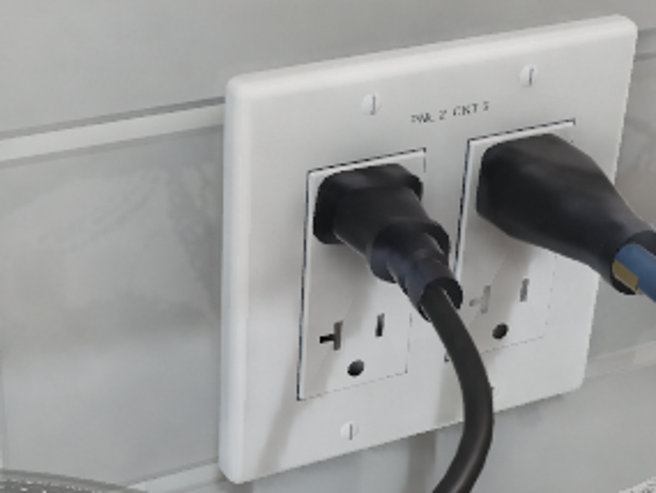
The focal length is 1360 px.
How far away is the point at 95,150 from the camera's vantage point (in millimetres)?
307

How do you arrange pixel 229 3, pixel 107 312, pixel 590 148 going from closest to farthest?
pixel 229 3 → pixel 107 312 → pixel 590 148

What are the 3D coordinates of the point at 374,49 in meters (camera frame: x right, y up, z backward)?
(0.011, 0.048, -0.331)

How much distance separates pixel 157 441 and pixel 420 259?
91mm

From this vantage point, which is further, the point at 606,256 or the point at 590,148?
the point at 590,148

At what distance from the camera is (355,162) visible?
0.33m

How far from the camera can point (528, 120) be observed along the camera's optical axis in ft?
1.16

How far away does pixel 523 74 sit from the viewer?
1.136ft

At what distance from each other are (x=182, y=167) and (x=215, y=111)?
0.60 inches

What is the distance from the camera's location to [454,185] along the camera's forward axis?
35.2 cm

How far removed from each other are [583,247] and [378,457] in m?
0.10

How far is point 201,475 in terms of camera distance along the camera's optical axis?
365mm

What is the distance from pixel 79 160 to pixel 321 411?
0.335 feet

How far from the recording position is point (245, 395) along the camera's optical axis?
1.146ft

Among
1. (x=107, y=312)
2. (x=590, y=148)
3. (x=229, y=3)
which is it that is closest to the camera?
(x=229, y=3)

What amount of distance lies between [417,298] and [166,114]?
71 mm

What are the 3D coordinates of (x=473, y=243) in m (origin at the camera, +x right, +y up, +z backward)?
(0.038, 0.001, -0.362)

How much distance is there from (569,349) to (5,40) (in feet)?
0.64

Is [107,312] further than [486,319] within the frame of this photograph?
No

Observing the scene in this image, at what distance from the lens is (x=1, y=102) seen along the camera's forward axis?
29.1 cm

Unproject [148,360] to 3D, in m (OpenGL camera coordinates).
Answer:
(-0.045, -0.029, -0.340)

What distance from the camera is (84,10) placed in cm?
29.1

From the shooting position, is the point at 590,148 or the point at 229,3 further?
the point at 590,148
